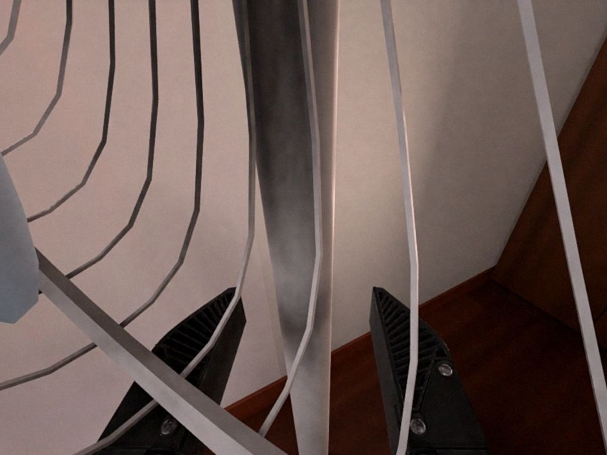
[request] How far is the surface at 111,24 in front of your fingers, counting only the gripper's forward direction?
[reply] 1.1 cm
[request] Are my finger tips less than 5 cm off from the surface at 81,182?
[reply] No
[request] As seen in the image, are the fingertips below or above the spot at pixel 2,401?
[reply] Above
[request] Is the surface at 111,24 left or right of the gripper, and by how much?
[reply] 7.1 cm to the left
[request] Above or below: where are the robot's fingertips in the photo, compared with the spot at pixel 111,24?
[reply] Below
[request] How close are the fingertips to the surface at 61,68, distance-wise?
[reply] 15.3 cm
